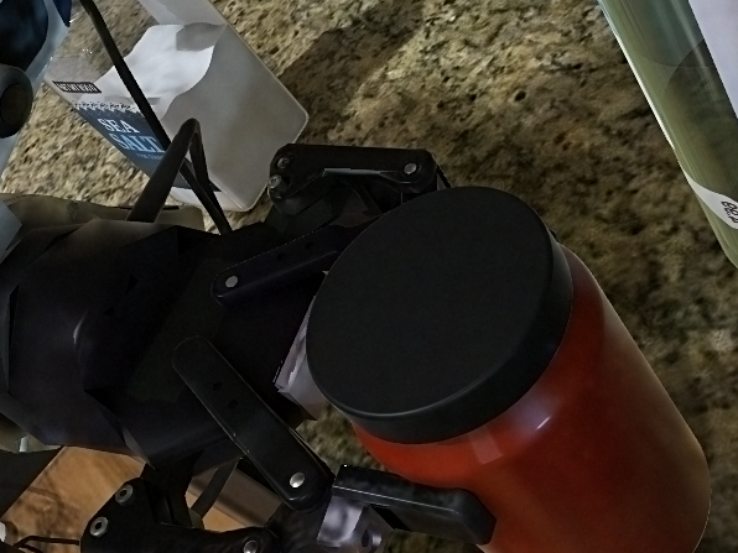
### The surface at <416, 144> farther than the surface at <492, 325> by, in centimeters? Digits only.
30.2

### What's the distance from my viewpoint to the surface at <481, 494>, in centimeters? Digits only.
23.3

### Please tell me the depth of the surface at <651, 481> as seen from the camera. [centimeters] Digits only.
25.5

### Is the surface at <164, 168> farther from the camera than the surface at <505, 188>, or is it the other way around?
surface at <505, 188>

### The surface at <651, 481> from the surface at <492, 325>, distance, in centimeters? Digits only.
7.6

### For this image, determine the depth of the surface at <620, 215>. [centimeters] Digits only.
41.3

